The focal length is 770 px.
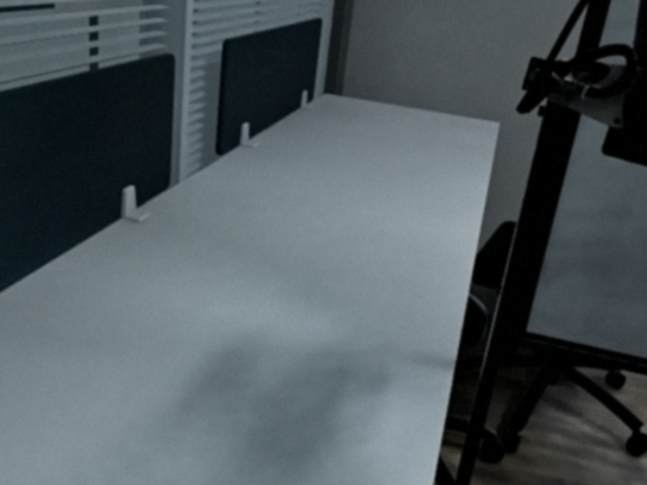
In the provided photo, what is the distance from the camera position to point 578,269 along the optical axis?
88.7 centimetres

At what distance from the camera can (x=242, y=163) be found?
5.674 ft

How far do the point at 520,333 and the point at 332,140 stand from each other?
1.190m

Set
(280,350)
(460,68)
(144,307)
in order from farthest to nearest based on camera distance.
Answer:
(460,68) → (144,307) → (280,350)

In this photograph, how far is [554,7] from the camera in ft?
8.044

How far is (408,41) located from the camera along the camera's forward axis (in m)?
2.589

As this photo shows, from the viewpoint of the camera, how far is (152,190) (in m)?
1.419

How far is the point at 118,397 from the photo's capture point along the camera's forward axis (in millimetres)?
813

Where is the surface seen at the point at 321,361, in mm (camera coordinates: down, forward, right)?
(147, 937, -2)

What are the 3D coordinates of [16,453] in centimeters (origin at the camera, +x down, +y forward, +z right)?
(19.7, 70.7, -28.7)

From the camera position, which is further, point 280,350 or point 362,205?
point 362,205

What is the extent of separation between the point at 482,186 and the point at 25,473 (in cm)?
133.0

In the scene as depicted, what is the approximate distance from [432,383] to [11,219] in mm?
578

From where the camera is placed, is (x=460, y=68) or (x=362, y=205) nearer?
(x=362, y=205)

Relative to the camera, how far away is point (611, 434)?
89.55 inches

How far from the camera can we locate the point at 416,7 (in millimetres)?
2550

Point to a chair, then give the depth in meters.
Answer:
[550,377], 2.270 meters

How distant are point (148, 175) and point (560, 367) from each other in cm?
148.5
